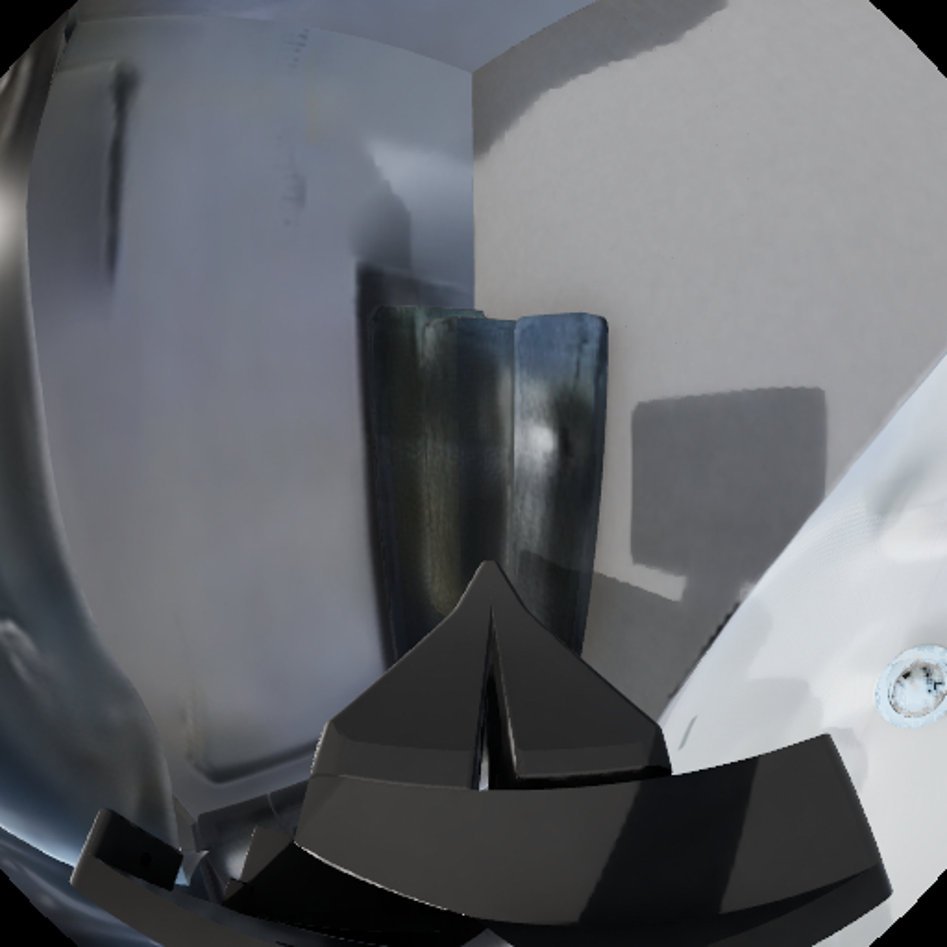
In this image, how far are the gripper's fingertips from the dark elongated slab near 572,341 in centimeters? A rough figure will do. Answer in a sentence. The dark elongated slab near 572,341 sits 7 centimeters from the gripper's fingertips.
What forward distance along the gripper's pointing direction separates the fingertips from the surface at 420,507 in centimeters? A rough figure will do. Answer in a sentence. Along the tool axis, the surface at 420,507 sits beyond the tool tip by 3 centimeters.
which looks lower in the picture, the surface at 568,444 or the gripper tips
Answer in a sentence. In the picture, the gripper tips appear lower than the surface at 568,444.
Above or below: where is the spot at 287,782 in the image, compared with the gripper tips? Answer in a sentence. The spot at 287,782 appears below the gripper tips in the image.
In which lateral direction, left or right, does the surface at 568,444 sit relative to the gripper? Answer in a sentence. To center on the surface at 568,444, the arm must translate right.
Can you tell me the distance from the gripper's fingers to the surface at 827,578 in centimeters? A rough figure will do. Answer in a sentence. Distance from the claw tips to the surface at 827,578 is estimated at 15 centimeters.
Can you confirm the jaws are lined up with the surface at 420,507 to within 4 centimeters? Yes.
